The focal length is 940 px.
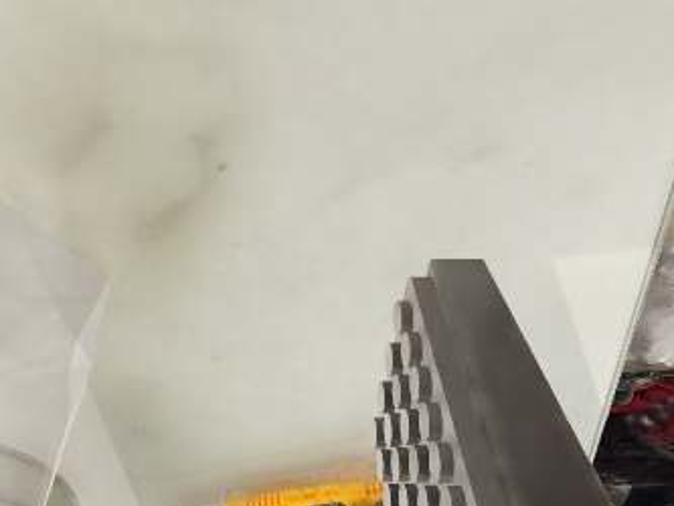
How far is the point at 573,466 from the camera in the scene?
0.069 metres

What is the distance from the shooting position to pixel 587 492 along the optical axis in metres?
0.067

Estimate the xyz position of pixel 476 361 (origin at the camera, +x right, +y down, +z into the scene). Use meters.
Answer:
(0.011, 0.008, 0.076)

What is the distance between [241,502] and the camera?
494 millimetres

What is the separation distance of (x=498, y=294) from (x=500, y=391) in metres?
0.011

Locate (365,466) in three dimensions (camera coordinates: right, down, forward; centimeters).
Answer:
(1.4, 11.0, 49.1)

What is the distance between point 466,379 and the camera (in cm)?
7.5

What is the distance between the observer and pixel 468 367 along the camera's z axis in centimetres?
7.6

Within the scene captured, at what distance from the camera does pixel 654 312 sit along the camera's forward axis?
464 millimetres

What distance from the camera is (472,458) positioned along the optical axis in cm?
6.9

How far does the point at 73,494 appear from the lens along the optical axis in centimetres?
49.1
